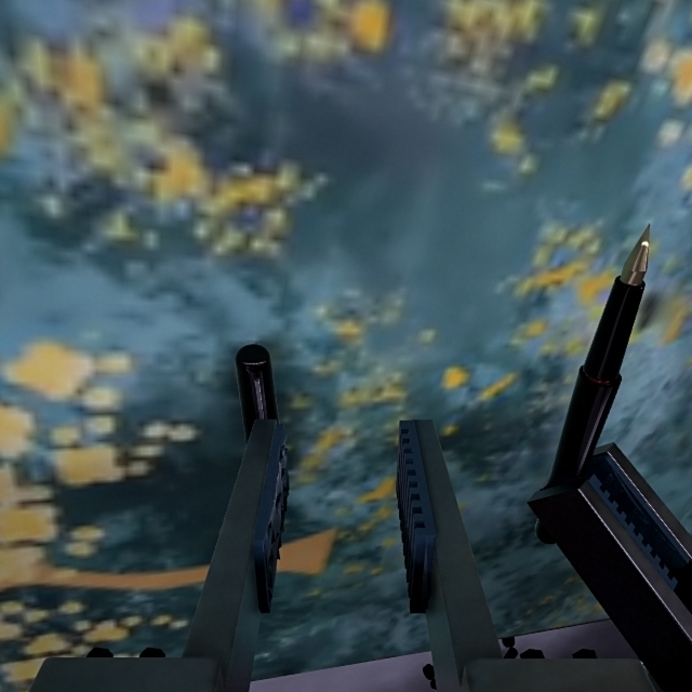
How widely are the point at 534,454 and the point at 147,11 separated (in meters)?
0.202

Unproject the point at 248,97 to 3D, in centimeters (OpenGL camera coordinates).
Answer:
(-2.2, 5.5, -12.1)

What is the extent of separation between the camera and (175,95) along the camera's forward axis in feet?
0.384

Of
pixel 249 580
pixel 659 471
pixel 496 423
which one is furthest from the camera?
pixel 659 471

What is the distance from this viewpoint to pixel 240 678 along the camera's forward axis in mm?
96

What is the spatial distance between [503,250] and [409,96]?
5.5 cm

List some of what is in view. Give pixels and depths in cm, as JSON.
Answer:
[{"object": "black fountain pen", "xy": [622, 296], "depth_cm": 13.8}, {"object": "black pen cap", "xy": [248, 375], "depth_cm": 15.1}, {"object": "black pen barrel", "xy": [573, 456], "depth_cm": 17.1}]

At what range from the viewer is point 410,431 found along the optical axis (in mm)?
140

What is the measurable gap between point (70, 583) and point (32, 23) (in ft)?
0.591

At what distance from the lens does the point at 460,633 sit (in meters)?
0.091

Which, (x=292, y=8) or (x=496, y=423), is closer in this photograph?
(x=292, y=8)

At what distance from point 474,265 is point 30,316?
4.81 inches

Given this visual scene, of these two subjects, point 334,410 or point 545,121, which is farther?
point 334,410

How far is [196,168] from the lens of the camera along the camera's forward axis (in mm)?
127

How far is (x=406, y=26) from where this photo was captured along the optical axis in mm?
121

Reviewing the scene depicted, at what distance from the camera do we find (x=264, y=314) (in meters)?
0.154

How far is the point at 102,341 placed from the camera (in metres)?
0.146

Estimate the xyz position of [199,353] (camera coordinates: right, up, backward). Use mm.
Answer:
(-42, -2, -156)
